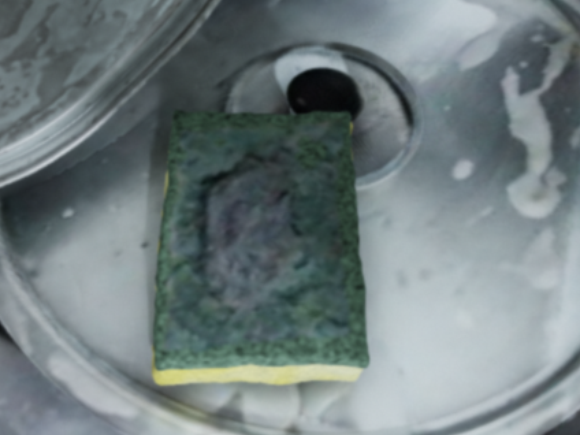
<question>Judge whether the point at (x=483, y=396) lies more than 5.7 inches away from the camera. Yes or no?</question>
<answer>Yes</answer>
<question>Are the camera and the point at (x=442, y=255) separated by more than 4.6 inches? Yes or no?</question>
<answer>Yes</answer>
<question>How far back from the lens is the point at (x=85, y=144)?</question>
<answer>12.0 inches</answer>
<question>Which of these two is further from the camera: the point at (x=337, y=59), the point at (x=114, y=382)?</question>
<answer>The point at (x=337, y=59)</answer>
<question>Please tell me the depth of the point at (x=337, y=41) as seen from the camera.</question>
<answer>13.1 inches</answer>
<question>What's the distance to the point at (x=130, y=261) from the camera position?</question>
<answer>10.9 inches</answer>
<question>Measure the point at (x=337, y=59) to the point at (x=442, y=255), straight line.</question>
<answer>4.3 inches</answer>
